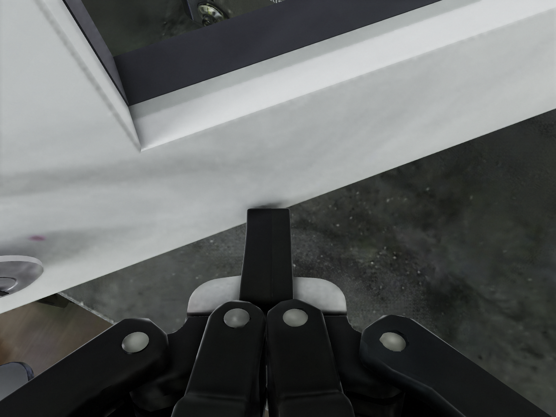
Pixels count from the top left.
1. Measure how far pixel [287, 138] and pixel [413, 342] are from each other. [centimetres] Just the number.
4.7
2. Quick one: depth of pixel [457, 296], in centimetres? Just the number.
60.1
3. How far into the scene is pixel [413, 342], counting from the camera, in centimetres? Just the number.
9.8
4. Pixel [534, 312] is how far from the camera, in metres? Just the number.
0.595
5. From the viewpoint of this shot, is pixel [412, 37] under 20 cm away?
Yes.
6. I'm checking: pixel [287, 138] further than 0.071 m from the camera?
Yes.
